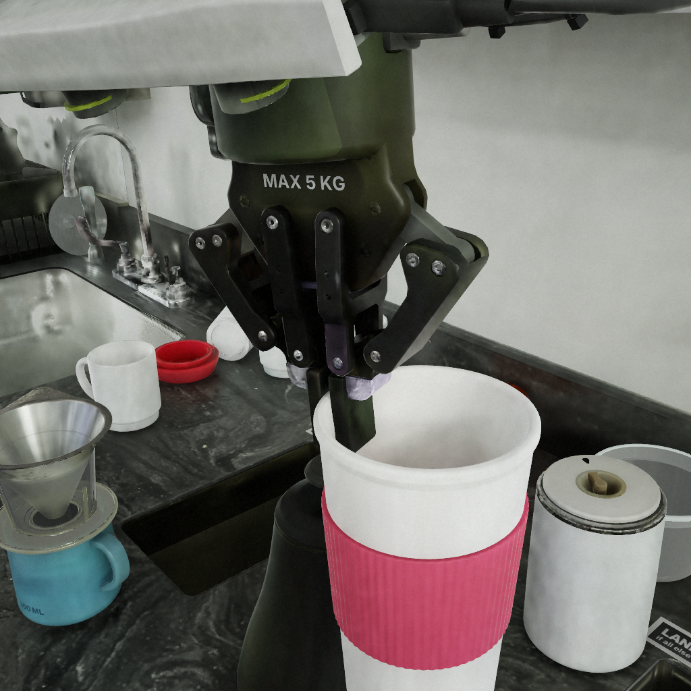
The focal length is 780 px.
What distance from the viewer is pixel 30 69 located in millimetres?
223

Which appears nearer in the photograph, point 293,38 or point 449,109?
point 293,38

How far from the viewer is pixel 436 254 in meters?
0.268

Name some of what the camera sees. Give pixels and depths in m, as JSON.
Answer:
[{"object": "white canister", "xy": [604, 600], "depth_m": 0.551}, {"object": "white mug", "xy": [130, 409], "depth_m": 0.915}, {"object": "coffee dripper", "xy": [61, 504], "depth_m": 0.593}, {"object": "faucet", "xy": [69, 173], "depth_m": 1.224}, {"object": "small red bowl", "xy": [188, 363], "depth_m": 1.038}, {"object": "metal filter cone", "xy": [43, 405], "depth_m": 0.645}]

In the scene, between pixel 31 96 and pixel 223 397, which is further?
pixel 31 96

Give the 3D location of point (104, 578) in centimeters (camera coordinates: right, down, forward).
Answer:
(-19.8, 19.1, 63.7)

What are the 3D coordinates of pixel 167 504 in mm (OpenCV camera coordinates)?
(-182, 162, 794)

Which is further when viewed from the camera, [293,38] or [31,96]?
[31,96]

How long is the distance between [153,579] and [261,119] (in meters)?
0.535

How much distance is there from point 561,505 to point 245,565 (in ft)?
1.835

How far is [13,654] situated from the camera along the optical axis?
24.12 inches

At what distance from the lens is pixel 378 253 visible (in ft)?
0.935

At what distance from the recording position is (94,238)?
1.479 m

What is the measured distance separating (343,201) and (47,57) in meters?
0.110

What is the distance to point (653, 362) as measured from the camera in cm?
76.3

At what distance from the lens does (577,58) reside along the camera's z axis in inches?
29.00

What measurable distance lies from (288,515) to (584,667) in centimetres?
26.5

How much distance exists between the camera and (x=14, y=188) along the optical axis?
1.557 meters
